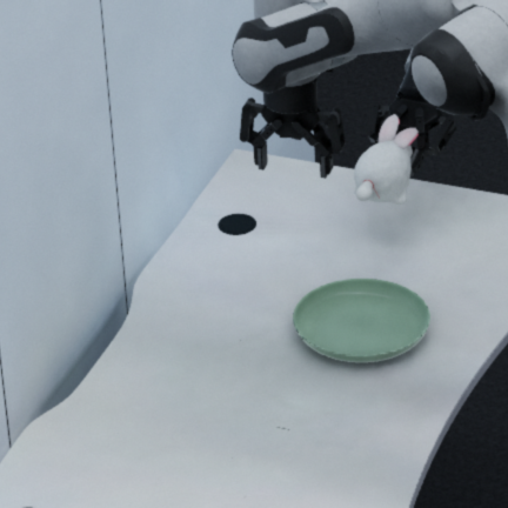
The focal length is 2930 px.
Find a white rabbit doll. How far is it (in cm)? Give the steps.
Pixel: (375, 184)
Edges: (362, 154), (410, 163)
Apparent size = sqrt((410 - 362)^2 + (163 - 154)^2) = 49 px
Real size ≈ 7.4 cm
Distance = focal length * real size / apparent size = 2930 * 7.4 / 49 = 442.5 cm
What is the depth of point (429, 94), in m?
3.54
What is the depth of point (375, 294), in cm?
439.3
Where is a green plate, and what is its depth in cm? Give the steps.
Pixel: (390, 325)
Edges: (293, 320), (430, 320)
Apparent size = 430 - 293 = 137 px
Real size ≈ 20.1 cm
Distance = focal length * real size / apparent size = 2930 * 20.1 / 137 = 429.9 cm
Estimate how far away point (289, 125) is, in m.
4.09
